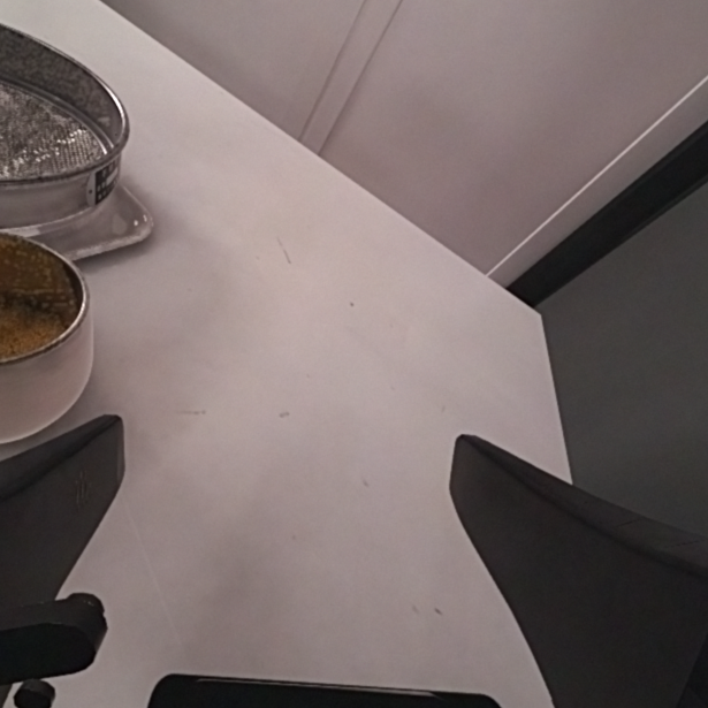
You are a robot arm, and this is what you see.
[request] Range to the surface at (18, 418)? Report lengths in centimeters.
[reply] approximately 13cm
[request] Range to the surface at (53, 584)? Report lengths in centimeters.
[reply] approximately 8cm
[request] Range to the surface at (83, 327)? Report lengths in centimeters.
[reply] approximately 13cm
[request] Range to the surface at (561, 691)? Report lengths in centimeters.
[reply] approximately 9cm
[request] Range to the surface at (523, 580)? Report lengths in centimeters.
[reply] approximately 10cm
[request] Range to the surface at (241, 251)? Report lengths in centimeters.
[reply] approximately 32cm
